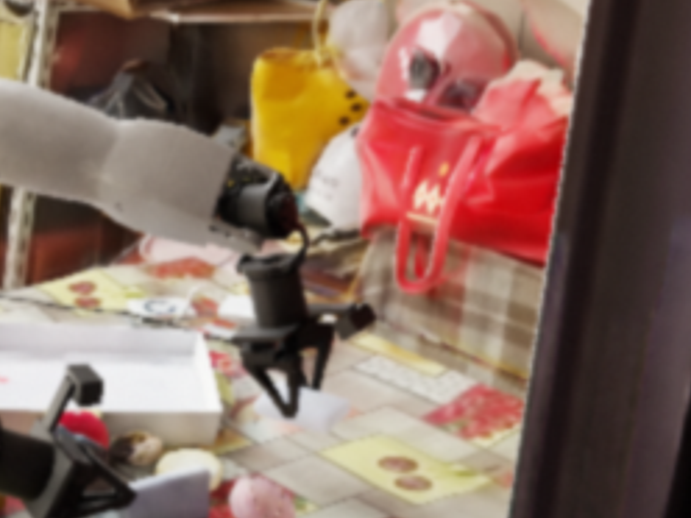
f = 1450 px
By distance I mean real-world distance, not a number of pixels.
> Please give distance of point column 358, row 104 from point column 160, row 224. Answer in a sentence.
I get 3.2 feet.
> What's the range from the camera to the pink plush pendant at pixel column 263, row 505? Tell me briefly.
Looks like 4.6 feet.
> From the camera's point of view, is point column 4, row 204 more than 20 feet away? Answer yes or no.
no
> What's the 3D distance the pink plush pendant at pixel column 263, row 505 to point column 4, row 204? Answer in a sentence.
It comes to 4.6 feet.
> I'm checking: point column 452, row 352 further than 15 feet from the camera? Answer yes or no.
no
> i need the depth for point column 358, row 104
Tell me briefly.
7.9 feet from the camera.
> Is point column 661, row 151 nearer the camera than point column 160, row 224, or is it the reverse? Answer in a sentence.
Point column 661, row 151 is the nearer one.
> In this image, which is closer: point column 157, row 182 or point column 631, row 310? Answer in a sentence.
It's point column 631, row 310.
